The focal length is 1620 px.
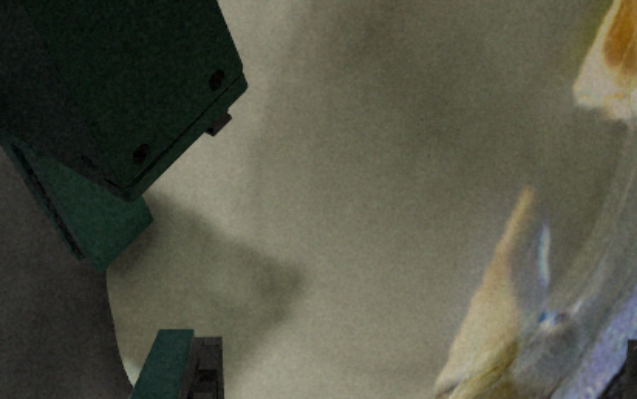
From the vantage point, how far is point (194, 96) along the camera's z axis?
387mm

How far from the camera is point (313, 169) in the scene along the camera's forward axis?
477mm

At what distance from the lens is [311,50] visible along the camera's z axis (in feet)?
1.613

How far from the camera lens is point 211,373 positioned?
0.176 m

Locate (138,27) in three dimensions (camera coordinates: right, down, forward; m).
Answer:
(-0.040, -0.038, 0.363)

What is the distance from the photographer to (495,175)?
0.424 m

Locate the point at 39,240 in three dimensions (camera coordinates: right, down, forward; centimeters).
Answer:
(-9.4, 1.4, 54.9)

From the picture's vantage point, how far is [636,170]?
380 millimetres

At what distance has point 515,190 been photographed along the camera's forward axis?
417mm

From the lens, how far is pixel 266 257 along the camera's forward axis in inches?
18.97

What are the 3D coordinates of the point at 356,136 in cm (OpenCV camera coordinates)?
(1.1, -1.8, 46.8)

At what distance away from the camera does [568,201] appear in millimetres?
403
